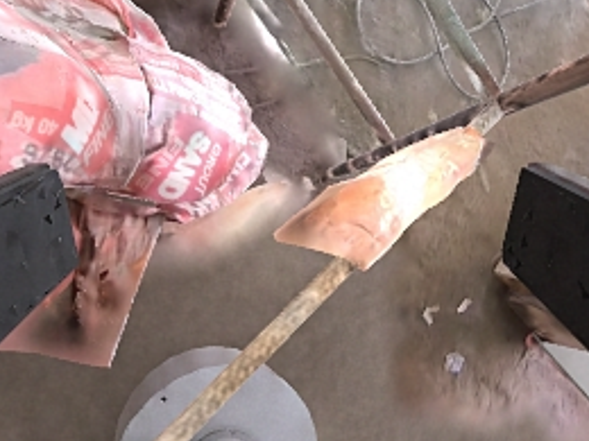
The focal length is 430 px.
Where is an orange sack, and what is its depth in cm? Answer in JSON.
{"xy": [352, 227], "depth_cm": 64.2}
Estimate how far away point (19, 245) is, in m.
0.076
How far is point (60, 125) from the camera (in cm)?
57.5
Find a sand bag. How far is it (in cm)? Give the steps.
Location: (186, 111)
Edge pixels: (172, 203), (191, 59)
Apparent span = √((191 - 172)² + (203 - 59)²) = 145 px
Real span ≈ 30.2 cm
Depth = focal length × real span / apparent span = 430 × 30.2 / 145 = 89.6 cm
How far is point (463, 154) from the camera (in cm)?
71.7
